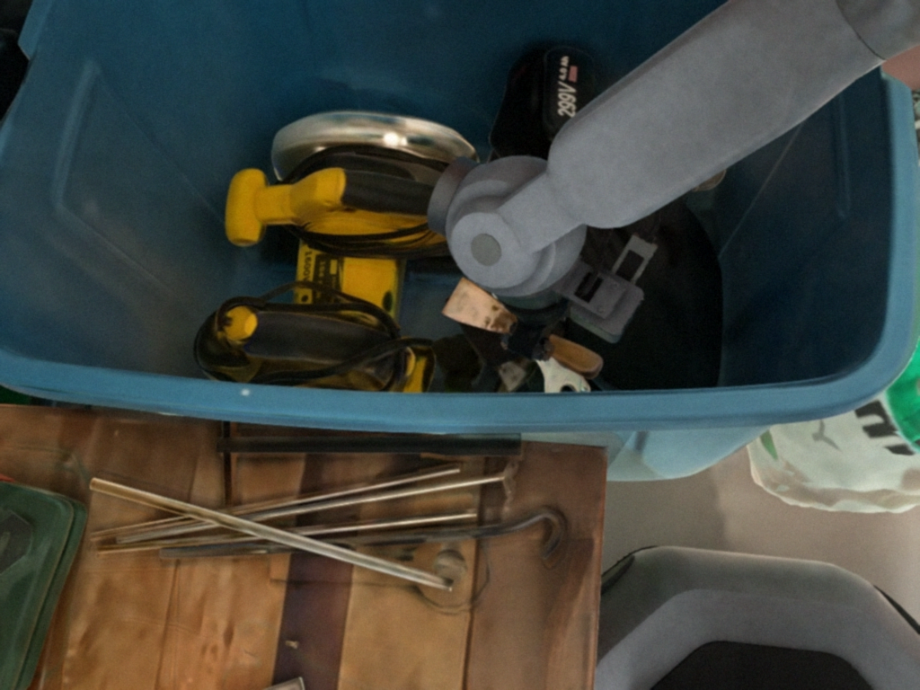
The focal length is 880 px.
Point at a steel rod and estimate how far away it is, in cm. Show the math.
Pixel: (204, 513)
Edge pixels: (90, 483), (452, 585)
Size in the image = sqrt((452 - 90)^2 + (585 - 483)^2) = 376 px
True size ≈ 29.0 cm
Depth = focal length * true size / size in the image = 880 * 29.0 / 376 = 67.9 cm
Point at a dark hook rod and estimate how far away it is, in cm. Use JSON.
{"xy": [345, 543], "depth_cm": 65.9}
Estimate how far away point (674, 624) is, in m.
1.072
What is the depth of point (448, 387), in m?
0.949
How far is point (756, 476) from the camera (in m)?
1.329
